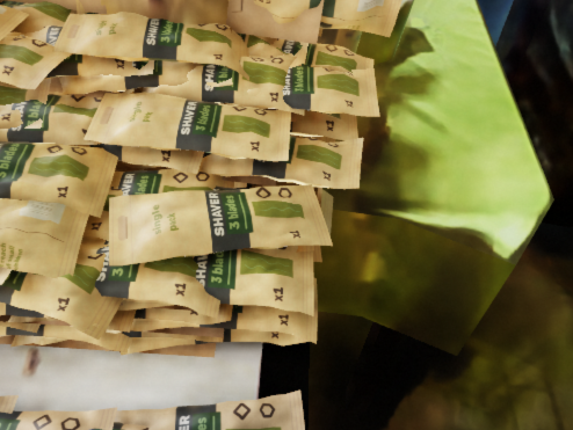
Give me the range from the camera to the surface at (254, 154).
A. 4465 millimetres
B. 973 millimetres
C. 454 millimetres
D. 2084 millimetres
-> C
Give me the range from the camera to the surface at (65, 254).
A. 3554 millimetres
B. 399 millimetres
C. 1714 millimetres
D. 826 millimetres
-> B
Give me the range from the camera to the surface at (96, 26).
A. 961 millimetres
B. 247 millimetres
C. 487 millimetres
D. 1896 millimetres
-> C
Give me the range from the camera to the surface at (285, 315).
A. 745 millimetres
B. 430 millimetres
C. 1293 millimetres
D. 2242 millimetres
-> B
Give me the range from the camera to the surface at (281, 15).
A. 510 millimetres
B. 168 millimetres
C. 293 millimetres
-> A
